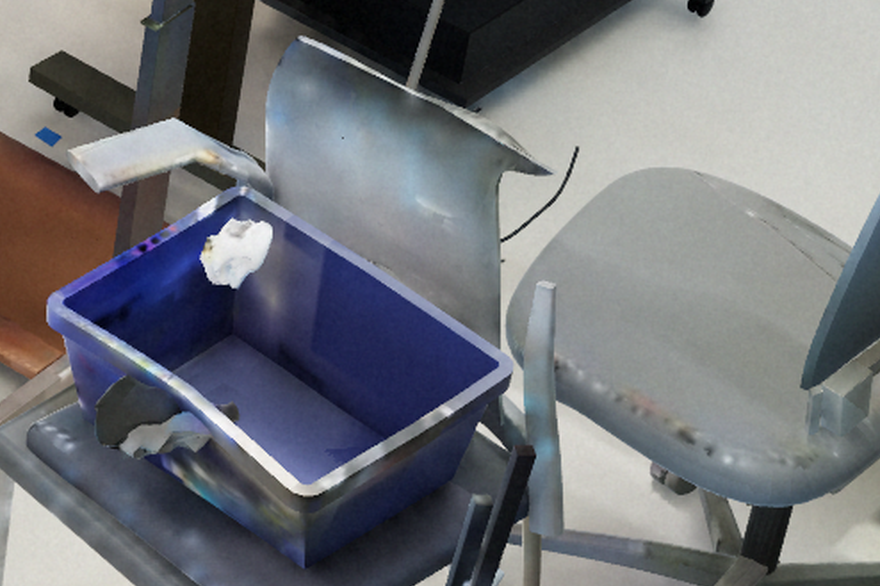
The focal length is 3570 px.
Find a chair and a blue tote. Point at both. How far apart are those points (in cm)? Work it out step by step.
Chair: at (125, 501), depth ≈ 403.4 cm
Blue tote: at (223, 321), depth ≈ 428.1 cm
Difference in the image plane ≈ 22.9 cm
Depth difference = 428.1 − 403.4 = 24.7 cm
Total distance = √(difference in the image plane² + depth difference²) = √(22.9² + 24.7²) = 33.7 cm
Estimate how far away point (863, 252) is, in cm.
411.2
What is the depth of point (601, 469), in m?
5.021
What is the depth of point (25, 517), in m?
4.748
